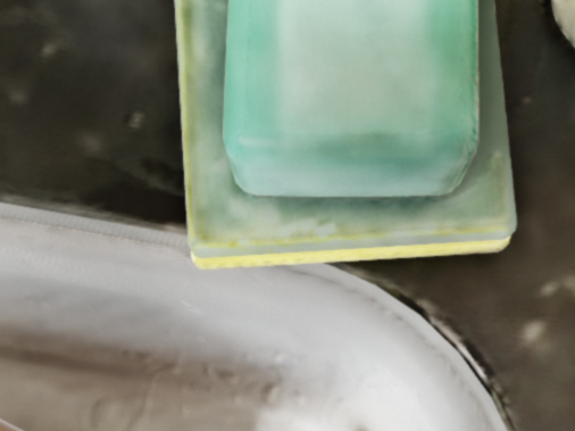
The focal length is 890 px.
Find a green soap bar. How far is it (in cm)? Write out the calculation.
Location: (318, 43)
Edge pixels: (227, 36), (478, 36)
Apparent span = 478 − 227 = 251 px
Real span ≈ 5.4 cm
Distance from the camera = focal length × real span ÷ apparent span = 890 × 5.4 ÷ 251 = 19.1 cm
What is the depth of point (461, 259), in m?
0.241
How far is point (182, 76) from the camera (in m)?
0.219
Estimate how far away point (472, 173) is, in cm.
22.2
